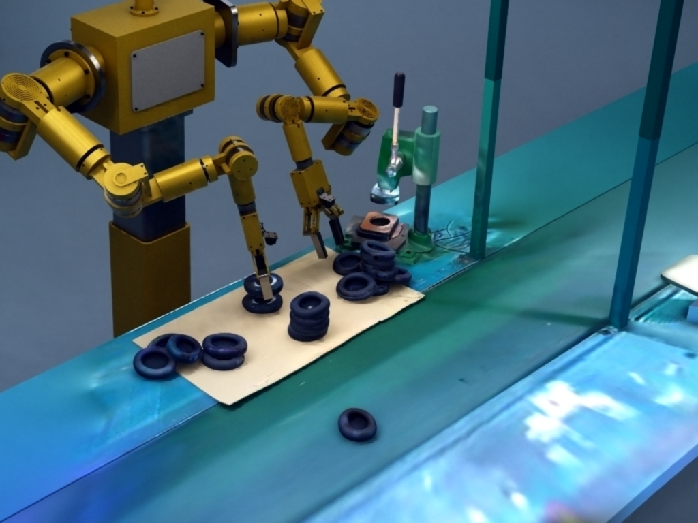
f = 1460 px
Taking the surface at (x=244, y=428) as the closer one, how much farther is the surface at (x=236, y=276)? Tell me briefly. Roughly 1.94 meters.
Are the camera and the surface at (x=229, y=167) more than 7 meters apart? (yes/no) No.
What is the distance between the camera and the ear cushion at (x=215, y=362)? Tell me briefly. Approximately 3.26 meters.
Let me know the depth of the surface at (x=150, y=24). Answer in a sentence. It's about 3.44 meters away.
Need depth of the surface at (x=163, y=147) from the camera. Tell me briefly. About 3.64 meters from the camera.
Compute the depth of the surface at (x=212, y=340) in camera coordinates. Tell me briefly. 3.31 meters.
